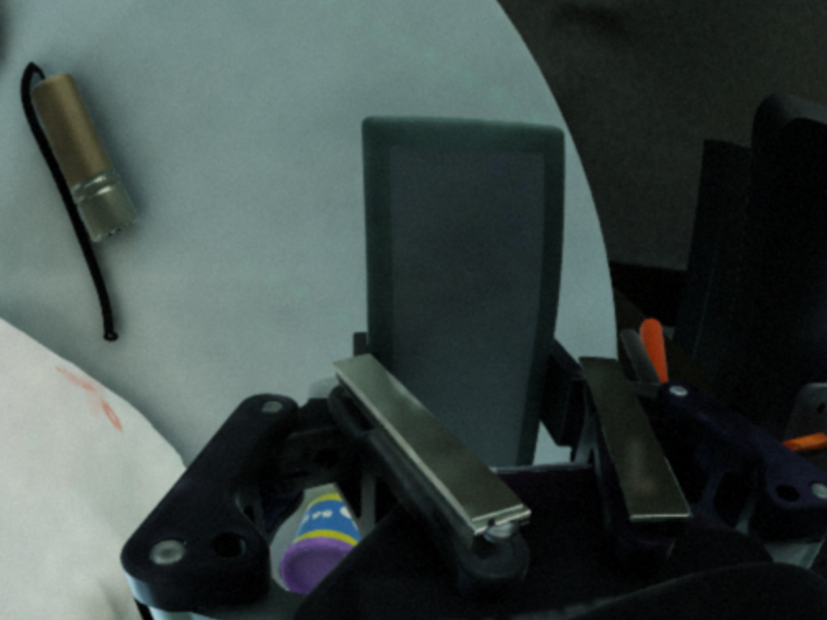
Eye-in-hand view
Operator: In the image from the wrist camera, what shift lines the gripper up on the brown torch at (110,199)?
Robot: 147 mm to the left, then 42 mm up
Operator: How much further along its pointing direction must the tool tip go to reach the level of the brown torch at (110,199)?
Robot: Roughly 90 mm
